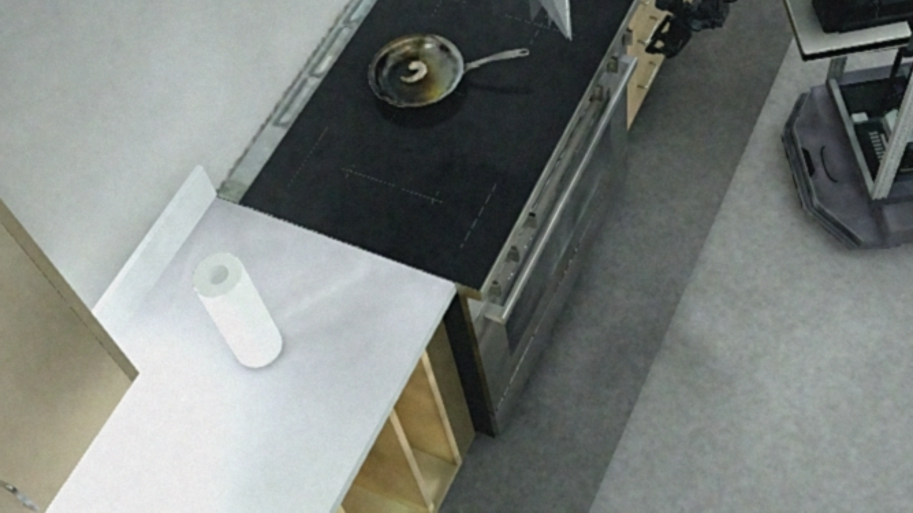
whats closer to the camera the frying pan at x=413, y=45 or the paper towel roll at x=259, y=335 The paper towel roll.
width check, the paper towel roll at x=259, y=335 vs 20 centimetres: is it wider
Yes or no? No.
